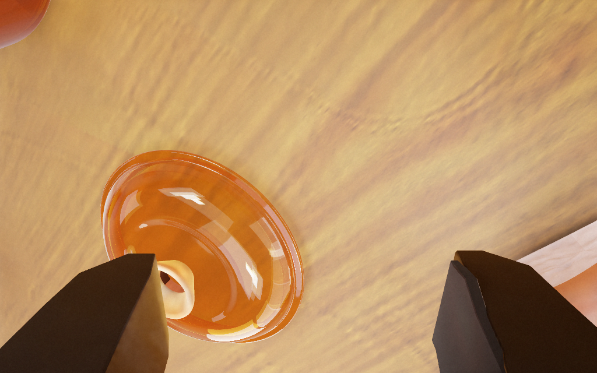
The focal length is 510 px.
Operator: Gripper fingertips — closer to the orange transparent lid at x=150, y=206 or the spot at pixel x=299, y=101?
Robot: The spot at pixel x=299, y=101.
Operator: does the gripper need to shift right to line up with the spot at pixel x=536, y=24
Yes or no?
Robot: Yes.
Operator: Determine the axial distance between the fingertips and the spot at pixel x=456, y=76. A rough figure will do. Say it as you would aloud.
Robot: Six centimetres.
